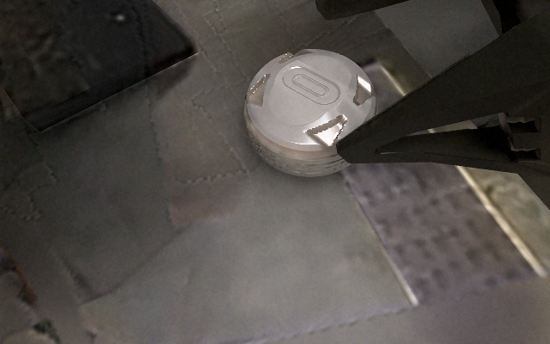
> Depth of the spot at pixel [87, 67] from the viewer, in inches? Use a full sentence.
The camera's distance to the spot at pixel [87, 67] comes out to 10 inches.
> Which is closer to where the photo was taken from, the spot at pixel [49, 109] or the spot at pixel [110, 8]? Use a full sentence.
Looking at the spot at pixel [49, 109] and the spot at pixel [110, 8], the camera sits closer to the spot at pixel [49, 109].
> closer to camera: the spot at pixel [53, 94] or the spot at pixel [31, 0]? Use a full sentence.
Comparing how far the spot at pixel [53, 94] and the spot at pixel [31, 0] are from the camera, the nearer is the spot at pixel [53, 94].
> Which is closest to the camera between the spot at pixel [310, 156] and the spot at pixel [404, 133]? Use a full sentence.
Looking at the spot at pixel [310, 156] and the spot at pixel [404, 133], the camera sits closer to the spot at pixel [404, 133].
